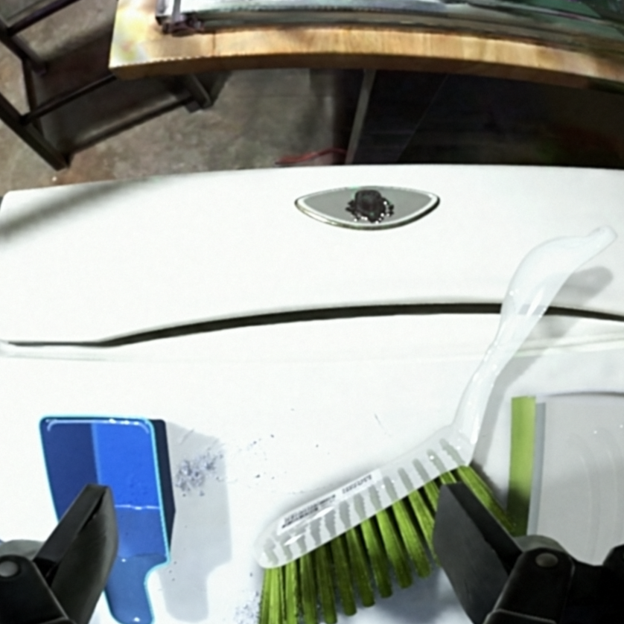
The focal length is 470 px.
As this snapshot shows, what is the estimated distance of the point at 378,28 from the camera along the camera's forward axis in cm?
36.5

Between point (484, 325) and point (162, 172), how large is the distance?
103.9cm

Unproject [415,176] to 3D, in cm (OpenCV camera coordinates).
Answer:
(7.3, -9.2, 31.3)

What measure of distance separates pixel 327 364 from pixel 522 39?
356mm

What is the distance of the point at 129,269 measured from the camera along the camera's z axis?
276mm

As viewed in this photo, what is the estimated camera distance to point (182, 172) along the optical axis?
1.125 m

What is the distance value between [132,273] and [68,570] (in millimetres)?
220

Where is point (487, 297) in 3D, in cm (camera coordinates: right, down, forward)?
(10.2, -0.7, 26.2)

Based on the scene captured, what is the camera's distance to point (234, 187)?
1.014 ft

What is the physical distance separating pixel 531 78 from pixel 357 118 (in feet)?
1.048

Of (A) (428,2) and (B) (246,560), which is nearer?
(B) (246,560)

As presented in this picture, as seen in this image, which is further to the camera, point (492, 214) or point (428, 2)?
point (428, 2)

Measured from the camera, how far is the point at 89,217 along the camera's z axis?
29.9 cm

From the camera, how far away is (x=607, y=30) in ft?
1.106

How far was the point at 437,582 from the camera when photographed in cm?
24.5

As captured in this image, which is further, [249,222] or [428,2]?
[428,2]

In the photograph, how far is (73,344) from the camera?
0.268m
